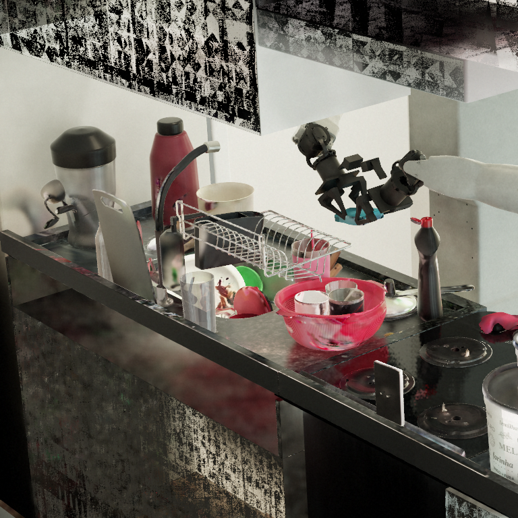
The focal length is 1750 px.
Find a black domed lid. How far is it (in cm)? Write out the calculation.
Location: (69, 155)
Opposite edges: (49, 148), (115, 145)
Size in pixels = √((115 - 49)² + (148 - 145)²) = 66 px
Actual size ≈ 17.4 cm
Depth = focal length × actual size / size in pixels = 1750 × 17.4 / 66 = 461.4 cm
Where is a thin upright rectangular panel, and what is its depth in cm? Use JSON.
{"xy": [388, 378], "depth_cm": 343.9}
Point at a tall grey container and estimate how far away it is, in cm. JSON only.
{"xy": [81, 236], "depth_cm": 467.3}
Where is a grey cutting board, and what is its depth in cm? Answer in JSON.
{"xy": [119, 241], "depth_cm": 421.7}
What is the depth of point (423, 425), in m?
3.552
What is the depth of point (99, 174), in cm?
459.7
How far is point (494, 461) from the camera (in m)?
3.304
